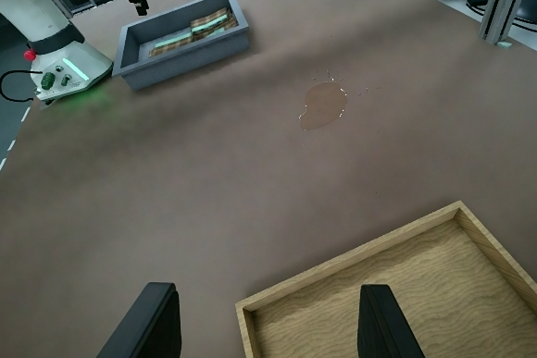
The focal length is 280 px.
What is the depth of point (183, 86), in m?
0.744
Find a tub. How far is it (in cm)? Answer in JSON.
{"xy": [166, 22], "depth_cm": 92.1}
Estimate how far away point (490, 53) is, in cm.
58.1
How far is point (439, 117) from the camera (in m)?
0.507
